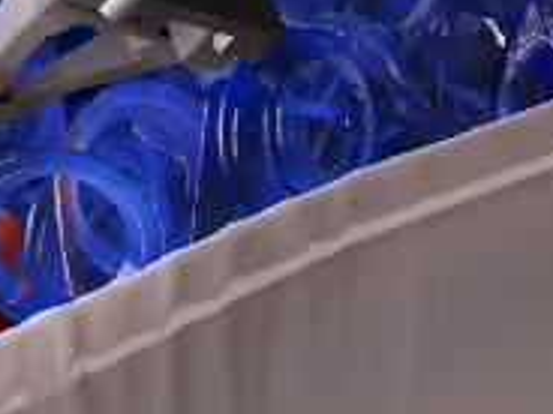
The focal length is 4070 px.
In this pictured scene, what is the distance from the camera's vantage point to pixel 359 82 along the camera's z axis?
126.0cm

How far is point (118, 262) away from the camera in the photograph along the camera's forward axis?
1255mm

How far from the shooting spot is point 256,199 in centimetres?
124.3

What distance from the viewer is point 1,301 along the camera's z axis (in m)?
1.235

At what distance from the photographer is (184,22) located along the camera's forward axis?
1.195m

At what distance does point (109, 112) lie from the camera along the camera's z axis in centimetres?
125.0

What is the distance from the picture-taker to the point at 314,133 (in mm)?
1340

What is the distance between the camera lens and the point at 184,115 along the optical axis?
126.5cm
